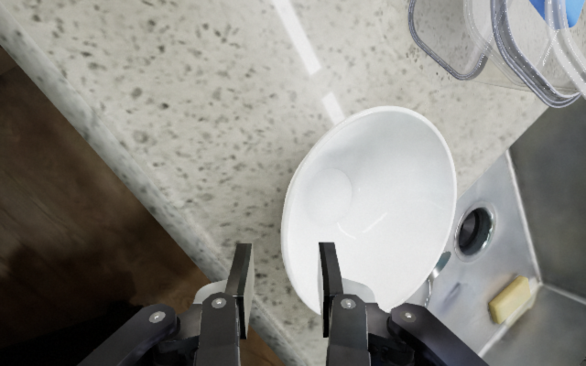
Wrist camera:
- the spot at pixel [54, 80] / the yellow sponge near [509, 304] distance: 79.7 cm
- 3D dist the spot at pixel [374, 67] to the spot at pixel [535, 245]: 66.1 cm
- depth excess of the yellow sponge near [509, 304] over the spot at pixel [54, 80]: 51.6 cm
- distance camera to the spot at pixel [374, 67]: 25.4 cm
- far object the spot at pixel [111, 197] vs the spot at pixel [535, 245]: the spot at pixel [111, 197]
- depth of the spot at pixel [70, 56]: 16.9 cm
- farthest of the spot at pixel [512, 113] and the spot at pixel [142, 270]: the spot at pixel [142, 270]
